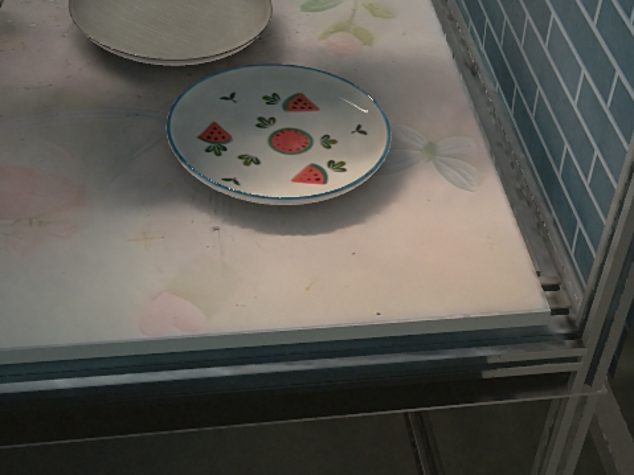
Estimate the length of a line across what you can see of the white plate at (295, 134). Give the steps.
Actual span ≈ 20.8 cm
Opposite edges: (166, 134), (391, 134)
Apparent span = 391 - 166 = 225 px
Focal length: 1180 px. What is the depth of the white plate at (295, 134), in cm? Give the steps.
Depth = focal length · actual span / apparent span = 1180 · 20.8 / 225 = 109.1 cm
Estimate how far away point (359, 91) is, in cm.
115.8
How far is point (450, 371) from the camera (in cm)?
99.8
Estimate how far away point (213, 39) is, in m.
1.218
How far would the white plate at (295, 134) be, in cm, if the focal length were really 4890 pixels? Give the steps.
Depth = focal length · actual span / apparent span = 4890 · 20.8 / 225 = 452.1 cm
